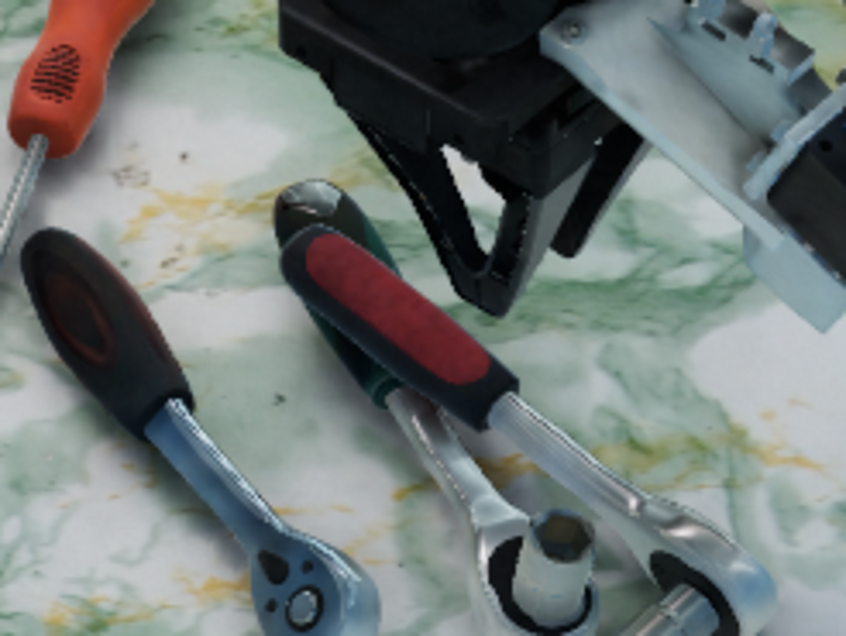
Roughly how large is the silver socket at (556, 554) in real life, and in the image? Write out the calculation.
True span ~ 2.8 cm
Opposite edges: (539, 618), (570, 508)
Apparent span = sqrt((570 - 539)**2 + (618 - 508)**2) = 114 px
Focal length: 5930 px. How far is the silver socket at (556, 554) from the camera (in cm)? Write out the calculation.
Distance from the camera = focal length * true span / apparent span = 5930 * 2.8 / 114 = 145.6 cm
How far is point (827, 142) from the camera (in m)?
1.273
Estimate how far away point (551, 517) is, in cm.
138.0
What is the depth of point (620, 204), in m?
1.503
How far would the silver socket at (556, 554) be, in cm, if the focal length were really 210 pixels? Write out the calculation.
Distance from the camera = focal length * true span / apparent span = 210 * 2.8 / 114 = 5.2 cm
